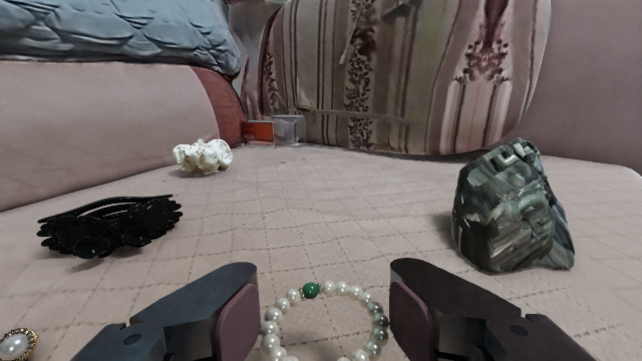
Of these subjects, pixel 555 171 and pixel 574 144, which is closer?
pixel 555 171

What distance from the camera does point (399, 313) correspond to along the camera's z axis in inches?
4.79

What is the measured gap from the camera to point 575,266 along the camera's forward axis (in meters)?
0.235

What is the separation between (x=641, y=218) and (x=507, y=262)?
23.0 cm

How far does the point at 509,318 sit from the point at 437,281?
0.030 metres

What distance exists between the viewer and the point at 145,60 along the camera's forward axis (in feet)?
1.716

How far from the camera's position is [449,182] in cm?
42.6

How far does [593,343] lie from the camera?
0.556 ft

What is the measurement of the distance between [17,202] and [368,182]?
48.3cm

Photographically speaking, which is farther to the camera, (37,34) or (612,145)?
(612,145)

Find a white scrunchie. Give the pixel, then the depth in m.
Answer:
(193,160), 0.426 m

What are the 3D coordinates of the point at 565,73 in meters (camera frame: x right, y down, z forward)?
(0.449, -0.196, 0.505)

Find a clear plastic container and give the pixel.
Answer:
(292, 132)

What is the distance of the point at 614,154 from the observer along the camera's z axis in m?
0.508

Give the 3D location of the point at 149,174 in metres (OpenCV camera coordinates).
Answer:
(-0.294, -0.009, 0.473)

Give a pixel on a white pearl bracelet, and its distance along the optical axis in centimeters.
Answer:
(268,329), 13.5 centimeters

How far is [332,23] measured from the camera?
1.863 ft

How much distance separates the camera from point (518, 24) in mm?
440

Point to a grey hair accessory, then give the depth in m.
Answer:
[489, 212], 0.246 m

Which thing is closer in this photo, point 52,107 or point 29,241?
point 29,241

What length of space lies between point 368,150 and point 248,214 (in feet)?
1.181
